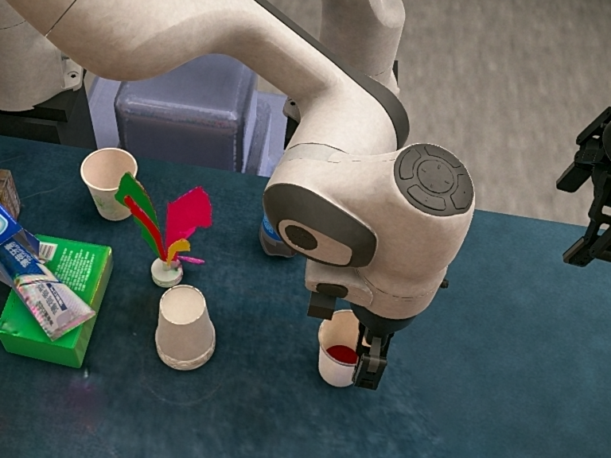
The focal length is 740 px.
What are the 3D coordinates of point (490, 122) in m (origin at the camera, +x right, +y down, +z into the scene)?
(0.563, -0.323, 2.242)

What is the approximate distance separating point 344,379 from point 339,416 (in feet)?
0.148

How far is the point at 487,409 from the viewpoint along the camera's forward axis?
3.008 ft

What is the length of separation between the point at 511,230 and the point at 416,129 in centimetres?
115.6

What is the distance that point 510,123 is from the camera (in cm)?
224.8

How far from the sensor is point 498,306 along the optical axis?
1003 millimetres

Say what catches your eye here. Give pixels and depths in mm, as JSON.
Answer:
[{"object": "colourful decoration", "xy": [192, 204], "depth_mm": 887}]

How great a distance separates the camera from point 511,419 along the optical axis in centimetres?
91.2

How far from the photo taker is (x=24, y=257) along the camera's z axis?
87.5 centimetres

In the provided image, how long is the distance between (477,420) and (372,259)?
366 millimetres

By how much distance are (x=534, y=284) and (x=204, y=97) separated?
565 millimetres

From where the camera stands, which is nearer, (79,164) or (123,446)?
(123,446)

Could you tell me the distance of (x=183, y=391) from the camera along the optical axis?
89.2cm

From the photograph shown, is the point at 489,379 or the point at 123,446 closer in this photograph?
the point at 123,446

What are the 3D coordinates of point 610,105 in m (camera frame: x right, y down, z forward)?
(0.968, -0.392, 2.337)

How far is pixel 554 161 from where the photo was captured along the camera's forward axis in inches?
85.71

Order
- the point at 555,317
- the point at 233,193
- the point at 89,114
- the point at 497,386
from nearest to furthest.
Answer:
the point at 497,386 < the point at 555,317 < the point at 233,193 < the point at 89,114

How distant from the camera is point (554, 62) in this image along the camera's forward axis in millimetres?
2429
